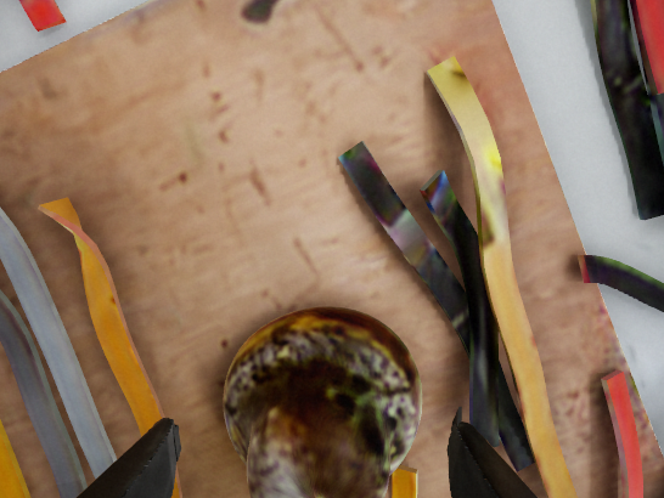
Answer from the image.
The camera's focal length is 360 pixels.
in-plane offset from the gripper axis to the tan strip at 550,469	right by 7.5 cm, down by 3.7 cm
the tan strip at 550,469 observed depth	11.8 cm
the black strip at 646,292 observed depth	12.2 cm
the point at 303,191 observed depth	11.5 cm
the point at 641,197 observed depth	12.2 cm
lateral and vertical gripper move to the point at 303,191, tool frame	left by 0.5 cm, up by 4.8 cm
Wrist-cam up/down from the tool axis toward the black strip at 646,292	up
